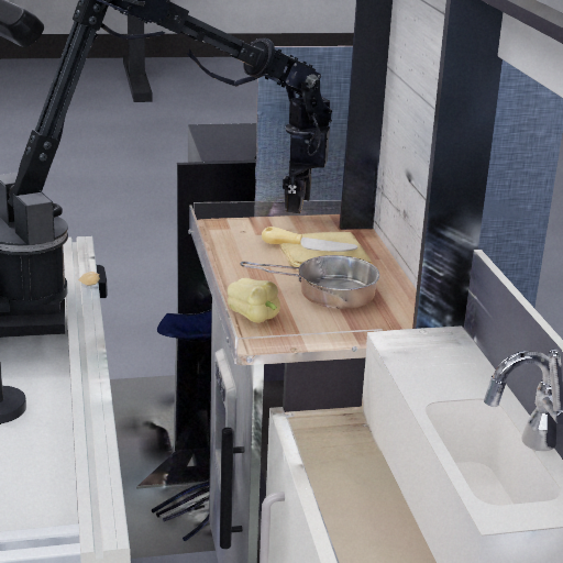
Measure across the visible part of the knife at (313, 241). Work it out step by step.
True span ≈ 13.2 cm
Edge pixels: (261, 233), (357, 248)
Span in the image = √((357 − 261)² + (248 − 233)²) = 97 px
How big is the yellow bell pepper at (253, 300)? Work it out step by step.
True span ≈ 6.3 cm
Edge pixels: (227, 300), (280, 300)
Span in the image = 280 − 227 = 53 px
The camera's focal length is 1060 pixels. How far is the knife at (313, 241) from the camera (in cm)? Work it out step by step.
Depth = focal length × true span / span in the image = 1060 × 13.2 / 97 = 144.2 cm
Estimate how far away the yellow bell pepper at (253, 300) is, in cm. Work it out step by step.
Depth = focal length × true span / span in the image = 1060 × 6.3 / 53 = 126.0 cm
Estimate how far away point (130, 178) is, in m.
3.198
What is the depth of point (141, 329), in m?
2.334
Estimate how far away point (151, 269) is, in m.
2.616
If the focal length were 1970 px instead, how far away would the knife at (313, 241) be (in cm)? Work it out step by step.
Depth = focal length × true span / span in the image = 1970 × 13.2 / 97 = 268.1 cm
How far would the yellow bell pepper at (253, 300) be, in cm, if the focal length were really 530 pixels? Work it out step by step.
Depth = focal length × true span / span in the image = 530 × 6.3 / 53 = 63.0 cm
